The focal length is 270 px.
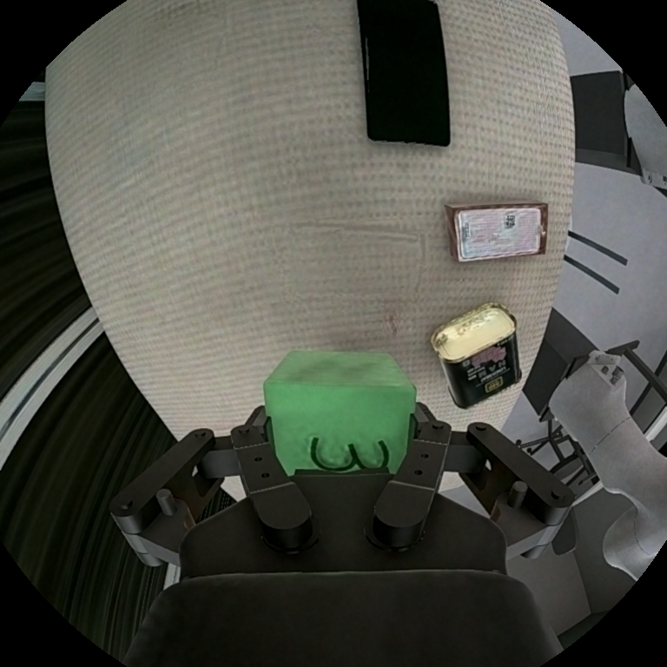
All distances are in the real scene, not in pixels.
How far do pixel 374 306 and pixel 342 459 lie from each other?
0.183m

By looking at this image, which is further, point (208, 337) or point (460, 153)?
point (208, 337)

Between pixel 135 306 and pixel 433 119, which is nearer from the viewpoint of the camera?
pixel 433 119

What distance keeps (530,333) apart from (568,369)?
176mm

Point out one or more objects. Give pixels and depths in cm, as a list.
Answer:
- luncheon meat can (486,342): 24.2 cm
- black smartphone (413,47): 12.6 cm

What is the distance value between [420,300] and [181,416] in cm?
39.1

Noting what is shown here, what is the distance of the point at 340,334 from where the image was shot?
295 mm

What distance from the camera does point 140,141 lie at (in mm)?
165

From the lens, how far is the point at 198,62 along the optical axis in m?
0.130

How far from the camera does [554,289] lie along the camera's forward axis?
267 millimetres

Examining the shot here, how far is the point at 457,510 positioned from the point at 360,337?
9.69 inches

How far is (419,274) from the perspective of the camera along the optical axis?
0.847 feet

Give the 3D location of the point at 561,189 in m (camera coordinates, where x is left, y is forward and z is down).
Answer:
(-0.257, 0.196, -0.162)

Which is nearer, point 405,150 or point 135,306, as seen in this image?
point 405,150

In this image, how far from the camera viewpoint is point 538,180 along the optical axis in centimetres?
19.4

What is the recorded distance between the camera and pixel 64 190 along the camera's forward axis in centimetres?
17.0

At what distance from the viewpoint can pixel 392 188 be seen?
0.211 meters

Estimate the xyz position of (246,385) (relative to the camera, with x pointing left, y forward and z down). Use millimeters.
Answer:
(113, 335, 67)
